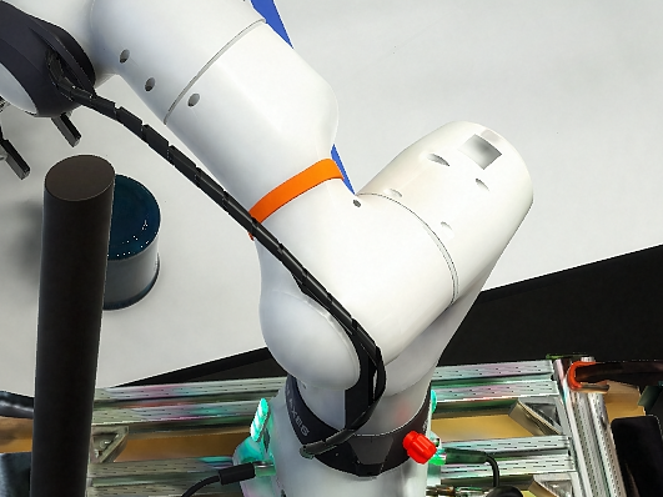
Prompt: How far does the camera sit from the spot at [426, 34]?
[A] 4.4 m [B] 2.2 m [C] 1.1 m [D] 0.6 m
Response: B

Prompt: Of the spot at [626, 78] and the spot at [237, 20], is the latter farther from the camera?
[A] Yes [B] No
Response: B

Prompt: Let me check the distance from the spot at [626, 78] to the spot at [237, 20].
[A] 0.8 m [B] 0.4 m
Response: A

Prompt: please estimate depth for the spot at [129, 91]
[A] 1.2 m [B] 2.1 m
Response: B

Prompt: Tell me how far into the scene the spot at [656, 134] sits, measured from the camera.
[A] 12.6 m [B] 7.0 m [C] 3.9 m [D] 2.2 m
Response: D

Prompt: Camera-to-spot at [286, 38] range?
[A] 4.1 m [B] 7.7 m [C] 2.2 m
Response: C

